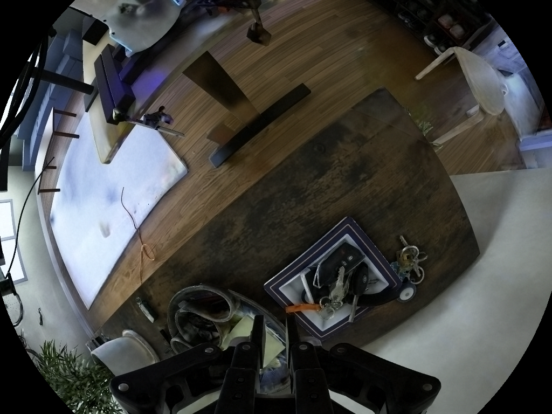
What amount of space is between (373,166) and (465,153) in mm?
1197

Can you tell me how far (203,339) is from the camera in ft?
1.074

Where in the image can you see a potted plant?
[120,356]

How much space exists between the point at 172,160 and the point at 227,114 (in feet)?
1.572

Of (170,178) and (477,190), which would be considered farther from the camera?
(170,178)

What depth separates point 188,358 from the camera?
0.220ft

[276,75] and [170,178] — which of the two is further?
[170,178]

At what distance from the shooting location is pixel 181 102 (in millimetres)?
1139

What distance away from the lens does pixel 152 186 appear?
4.020ft

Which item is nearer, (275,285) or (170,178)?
(275,285)

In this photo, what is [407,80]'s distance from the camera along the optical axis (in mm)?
843

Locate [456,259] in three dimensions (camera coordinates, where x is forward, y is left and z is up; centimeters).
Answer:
(23.8, -31.6, -9.2)

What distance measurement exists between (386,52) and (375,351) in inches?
57.61

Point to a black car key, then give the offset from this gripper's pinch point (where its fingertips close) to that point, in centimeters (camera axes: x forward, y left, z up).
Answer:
[363,276], offset (12.3, -12.3, -1.2)

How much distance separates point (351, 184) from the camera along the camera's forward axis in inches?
10.62

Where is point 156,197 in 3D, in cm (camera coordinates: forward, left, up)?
(122.2, 83.8, 7.0)

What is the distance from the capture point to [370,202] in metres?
0.266

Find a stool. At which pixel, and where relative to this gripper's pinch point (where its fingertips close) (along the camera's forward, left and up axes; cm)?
(476, 116), offset (32.1, -81.6, 45.3)

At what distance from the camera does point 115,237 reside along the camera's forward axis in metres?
1.378

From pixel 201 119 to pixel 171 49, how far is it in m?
0.873
